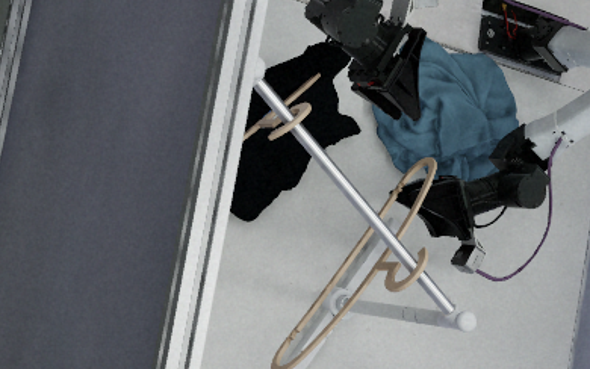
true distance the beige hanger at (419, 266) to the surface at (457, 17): 2.3 ft.
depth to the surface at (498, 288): 6.9 ft.
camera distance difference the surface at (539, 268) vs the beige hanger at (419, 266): 2.1 ft.
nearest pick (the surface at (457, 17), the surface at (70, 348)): The surface at (70, 348).
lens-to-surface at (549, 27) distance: 6.5 ft.
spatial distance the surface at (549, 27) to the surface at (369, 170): 1.4 ft.
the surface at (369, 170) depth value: 6.5 ft.
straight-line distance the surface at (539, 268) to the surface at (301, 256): 1.7 ft.
